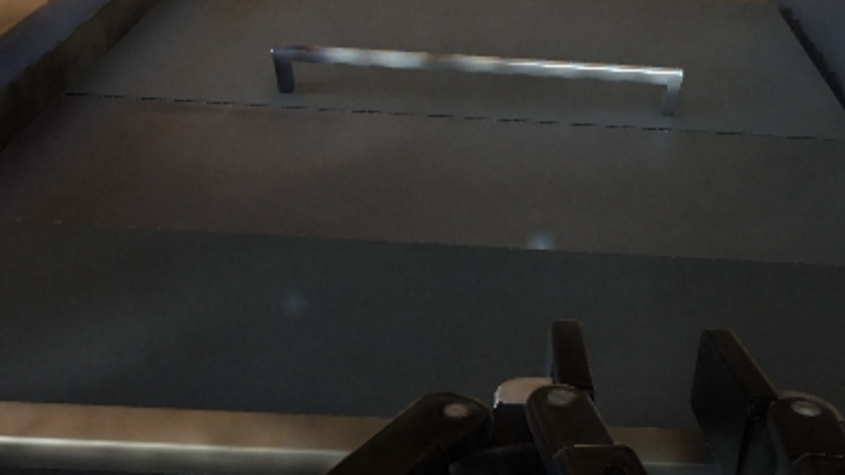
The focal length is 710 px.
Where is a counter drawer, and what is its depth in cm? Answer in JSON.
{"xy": [295, 33], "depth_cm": 68.6}
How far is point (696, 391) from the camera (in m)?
0.17
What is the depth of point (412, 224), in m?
0.47
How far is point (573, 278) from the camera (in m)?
0.26
